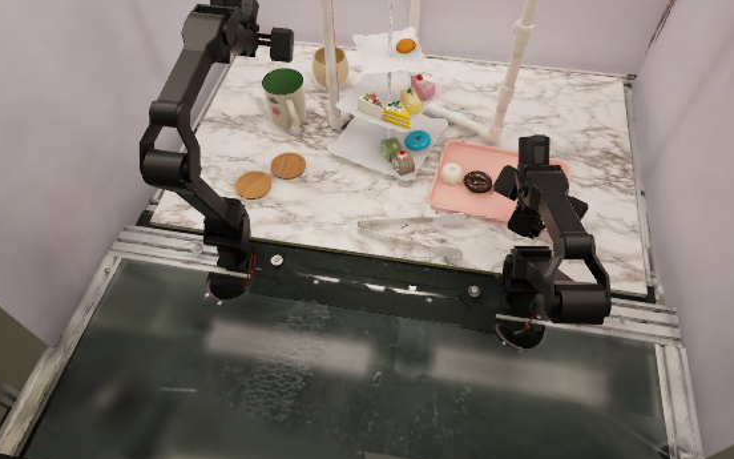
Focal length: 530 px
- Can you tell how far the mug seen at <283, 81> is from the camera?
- 139.9 cm
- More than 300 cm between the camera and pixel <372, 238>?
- no
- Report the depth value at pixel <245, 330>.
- 106.6 cm
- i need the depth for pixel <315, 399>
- 97.8 cm
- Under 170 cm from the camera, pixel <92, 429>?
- yes
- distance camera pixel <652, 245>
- 124.0 cm
